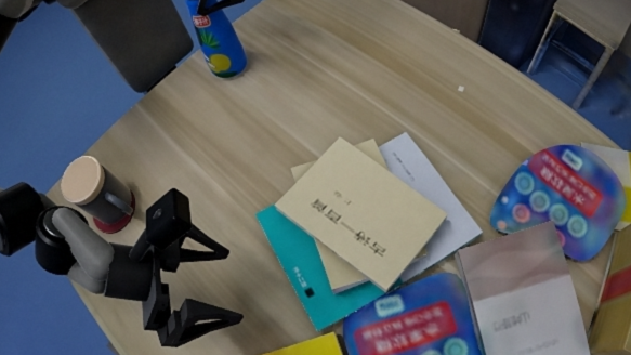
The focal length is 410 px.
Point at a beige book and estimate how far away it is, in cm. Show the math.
Position in the image: (365, 194)
Edge pixels: (308, 171), (417, 254)
Span in pixels = √((417 - 308)² + (254 - 171)²) = 137 px
Physical span ≈ 19.1 cm
Distance = focal length × physical span / span in pixels = 410 × 19.1 / 137 = 57.2 cm
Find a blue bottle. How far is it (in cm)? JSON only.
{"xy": [223, 55], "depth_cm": 68.7}
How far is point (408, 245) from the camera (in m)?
0.524
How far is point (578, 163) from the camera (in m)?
0.575
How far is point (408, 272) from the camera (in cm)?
55.5
